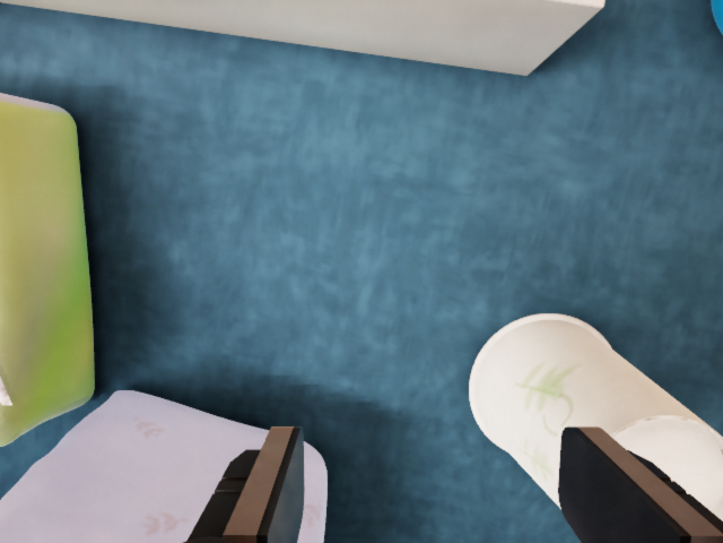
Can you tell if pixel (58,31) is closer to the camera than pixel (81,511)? nope
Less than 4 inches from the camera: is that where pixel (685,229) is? nope
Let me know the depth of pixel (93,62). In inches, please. 7.8 inches
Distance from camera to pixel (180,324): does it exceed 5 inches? yep
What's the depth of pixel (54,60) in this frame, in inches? 7.8 inches
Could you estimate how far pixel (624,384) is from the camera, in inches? 5.9 inches
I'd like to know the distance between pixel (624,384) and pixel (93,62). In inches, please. 9.9 inches
